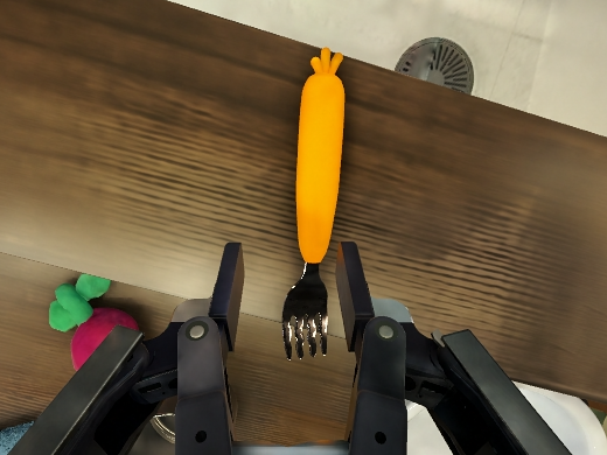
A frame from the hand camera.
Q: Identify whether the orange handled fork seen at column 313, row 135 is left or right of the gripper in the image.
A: For the orange handled fork, it's right.
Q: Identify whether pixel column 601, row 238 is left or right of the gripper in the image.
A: For pixel column 601, row 238, it's right.
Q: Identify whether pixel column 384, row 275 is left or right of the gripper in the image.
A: For pixel column 384, row 275, it's right.
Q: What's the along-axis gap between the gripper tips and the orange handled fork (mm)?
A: Approximately 40 mm.
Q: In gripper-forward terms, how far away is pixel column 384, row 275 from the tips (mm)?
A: Pixel column 384, row 275: 22 mm.
